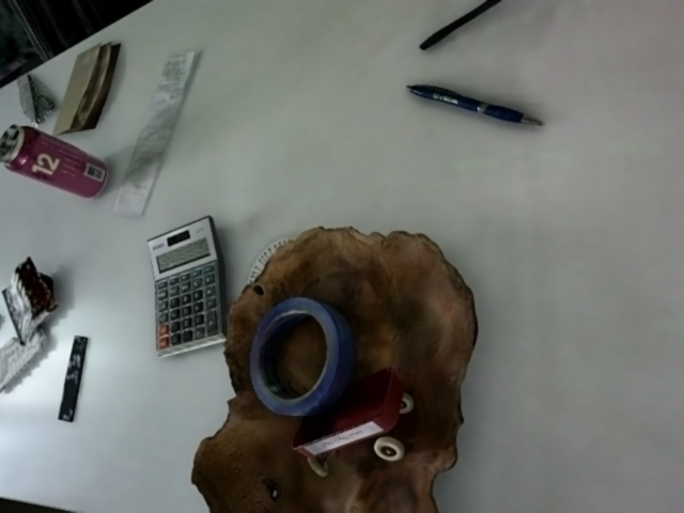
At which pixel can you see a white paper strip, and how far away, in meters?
(148, 160), 0.648 meters

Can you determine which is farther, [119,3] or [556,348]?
[119,3]

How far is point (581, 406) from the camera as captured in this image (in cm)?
31.6

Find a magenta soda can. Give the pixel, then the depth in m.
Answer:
[27,150], 0.595 m

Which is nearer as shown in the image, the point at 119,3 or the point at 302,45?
the point at 302,45

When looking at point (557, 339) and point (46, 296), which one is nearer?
point (557, 339)

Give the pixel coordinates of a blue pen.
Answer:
[441,94]

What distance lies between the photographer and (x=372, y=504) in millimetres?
333

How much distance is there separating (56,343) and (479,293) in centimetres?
59.4

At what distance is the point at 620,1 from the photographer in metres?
0.37

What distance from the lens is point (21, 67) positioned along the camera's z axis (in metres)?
1.50

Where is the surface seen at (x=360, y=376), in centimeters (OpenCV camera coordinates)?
(1.7, 10.5, 39.7)

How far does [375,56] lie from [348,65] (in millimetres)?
33

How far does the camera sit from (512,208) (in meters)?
0.38

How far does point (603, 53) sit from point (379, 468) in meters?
0.38

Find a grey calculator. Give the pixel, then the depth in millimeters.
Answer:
[182,276], 529 millimeters

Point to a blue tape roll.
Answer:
(269, 339)

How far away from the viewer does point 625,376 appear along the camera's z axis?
30.7cm

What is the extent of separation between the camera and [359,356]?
1.311ft

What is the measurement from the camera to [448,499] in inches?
13.55

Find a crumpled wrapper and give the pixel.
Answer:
(29,308)

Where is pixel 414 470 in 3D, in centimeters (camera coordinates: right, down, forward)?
(5.2, 15.4, 32.5)

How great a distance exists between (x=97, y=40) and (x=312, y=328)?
731 mm
